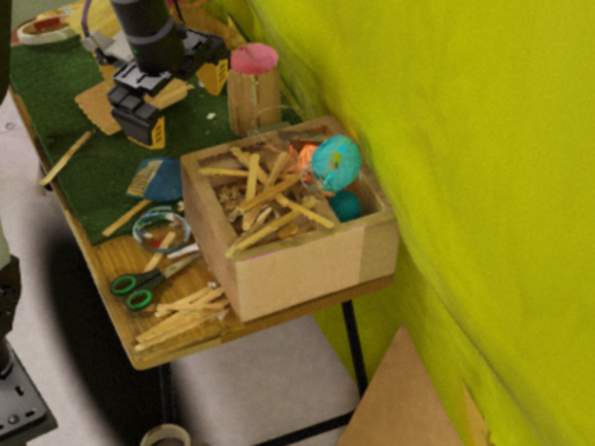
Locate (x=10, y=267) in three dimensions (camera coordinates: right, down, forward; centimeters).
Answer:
(-29.4, 4.5, 155.6)

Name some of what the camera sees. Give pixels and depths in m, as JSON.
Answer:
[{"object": "green black scissors", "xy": [155, 279], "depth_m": 1.736}, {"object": "cream tape roll", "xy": [25, 29], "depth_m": 2.103}]

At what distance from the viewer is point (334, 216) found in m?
1.67

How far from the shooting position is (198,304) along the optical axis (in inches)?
67.29

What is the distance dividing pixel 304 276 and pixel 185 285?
0.15m

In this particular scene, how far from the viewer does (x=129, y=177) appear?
186.9cm

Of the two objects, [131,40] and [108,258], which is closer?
[131,40]

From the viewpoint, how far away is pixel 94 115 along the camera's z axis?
76.72 inches

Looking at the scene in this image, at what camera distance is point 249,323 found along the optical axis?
1.70 meters

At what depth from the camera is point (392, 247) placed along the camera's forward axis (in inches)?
67.21

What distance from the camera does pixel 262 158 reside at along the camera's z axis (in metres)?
1.75

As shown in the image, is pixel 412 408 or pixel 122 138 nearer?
pixel 412 408

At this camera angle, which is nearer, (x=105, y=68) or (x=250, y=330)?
(x=250, y=330)

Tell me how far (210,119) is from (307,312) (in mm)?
345

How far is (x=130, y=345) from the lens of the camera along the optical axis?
1678 mm

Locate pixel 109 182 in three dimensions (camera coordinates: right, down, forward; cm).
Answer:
(-23.0, -4.9, 186.3)

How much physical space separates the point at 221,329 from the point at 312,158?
0.708ft

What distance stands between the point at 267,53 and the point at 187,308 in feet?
1.19
